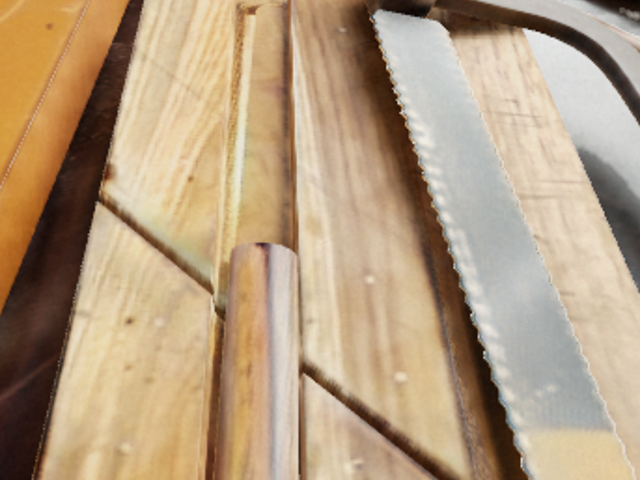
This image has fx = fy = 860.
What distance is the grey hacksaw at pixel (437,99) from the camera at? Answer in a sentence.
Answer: I'd say 26.7 centimetres.
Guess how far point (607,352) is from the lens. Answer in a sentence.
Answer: The camera is 21.8 centimetres from point (607,352).
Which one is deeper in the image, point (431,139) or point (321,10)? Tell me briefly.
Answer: Probably point (321,10).
